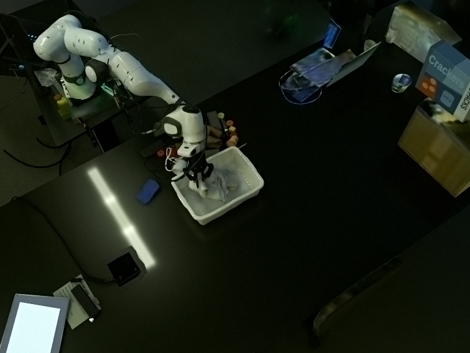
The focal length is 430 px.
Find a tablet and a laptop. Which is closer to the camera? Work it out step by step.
Tablet: pixel (22, 348), depth ≈ 169.4 cm
Laptop: pixel (338, 65), depth ≈ 237.9 cm
Comparison: 169.4 < 237.9
Closer: tablet
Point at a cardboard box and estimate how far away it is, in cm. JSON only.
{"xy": [445, 146], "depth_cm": 185.2}
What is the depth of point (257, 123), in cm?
223.1
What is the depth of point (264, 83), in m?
2.367
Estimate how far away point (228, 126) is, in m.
2.232
